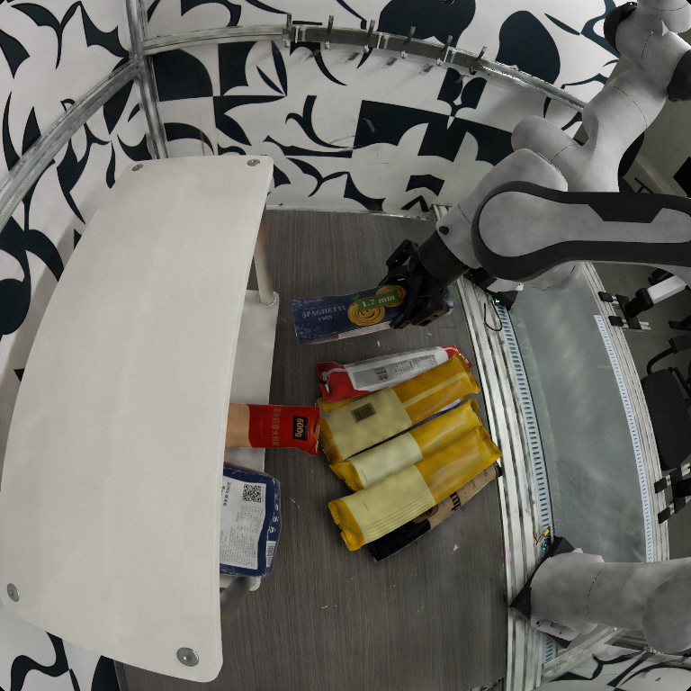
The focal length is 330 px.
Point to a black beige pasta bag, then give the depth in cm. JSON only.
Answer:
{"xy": [447, 505], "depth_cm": 49.5}

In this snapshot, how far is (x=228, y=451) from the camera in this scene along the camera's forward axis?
459 millimetres

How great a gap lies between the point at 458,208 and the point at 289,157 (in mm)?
510

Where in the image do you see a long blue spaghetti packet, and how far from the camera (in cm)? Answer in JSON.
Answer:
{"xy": [326, 317], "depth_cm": 52.1}

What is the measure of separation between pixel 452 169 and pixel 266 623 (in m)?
1.057

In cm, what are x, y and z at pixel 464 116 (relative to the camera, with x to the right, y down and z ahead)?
(27.7, -53.2, 61.8)

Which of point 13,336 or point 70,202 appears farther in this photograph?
point 70,202

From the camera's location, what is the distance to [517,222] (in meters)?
0.254

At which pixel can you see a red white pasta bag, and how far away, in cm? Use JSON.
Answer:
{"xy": [342, 384], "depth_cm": 56.3}

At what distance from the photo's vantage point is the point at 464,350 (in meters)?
0.675

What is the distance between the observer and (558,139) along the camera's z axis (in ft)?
1.416

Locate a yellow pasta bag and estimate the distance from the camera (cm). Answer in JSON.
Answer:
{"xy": [370, 471], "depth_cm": 50.4}

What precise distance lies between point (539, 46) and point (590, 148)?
30.7 centimetres

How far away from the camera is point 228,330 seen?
23.9cm

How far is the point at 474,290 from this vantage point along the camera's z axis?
30.06 inches

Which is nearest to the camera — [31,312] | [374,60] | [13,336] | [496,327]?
[13,336]

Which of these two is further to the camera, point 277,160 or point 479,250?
point 277,160

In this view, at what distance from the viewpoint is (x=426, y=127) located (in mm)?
651

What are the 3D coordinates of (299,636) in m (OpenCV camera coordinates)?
(-0.074, 0.467, 0.391)

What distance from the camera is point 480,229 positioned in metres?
0.286

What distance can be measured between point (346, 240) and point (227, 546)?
0.668 metres
